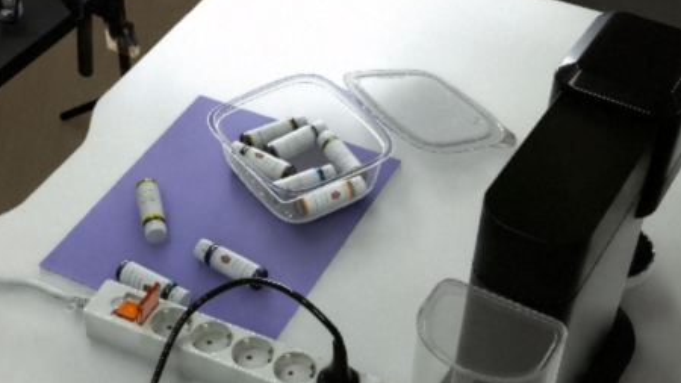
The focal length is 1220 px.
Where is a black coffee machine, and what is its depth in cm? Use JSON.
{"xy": [622, 96], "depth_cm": 93.7}
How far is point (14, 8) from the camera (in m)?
1.475
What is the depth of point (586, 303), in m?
0.948
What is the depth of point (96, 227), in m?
1.271
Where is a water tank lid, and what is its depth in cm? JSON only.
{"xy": [465, 312], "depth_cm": 87.4}
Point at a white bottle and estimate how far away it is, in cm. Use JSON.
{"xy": [147, 214], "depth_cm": 125.4}
